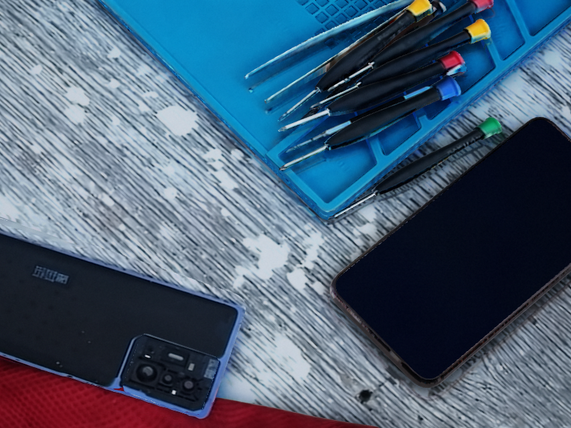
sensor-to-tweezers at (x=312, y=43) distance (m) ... 1.132
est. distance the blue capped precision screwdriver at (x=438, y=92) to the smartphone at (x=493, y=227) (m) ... 0.087
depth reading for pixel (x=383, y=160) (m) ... 1.102
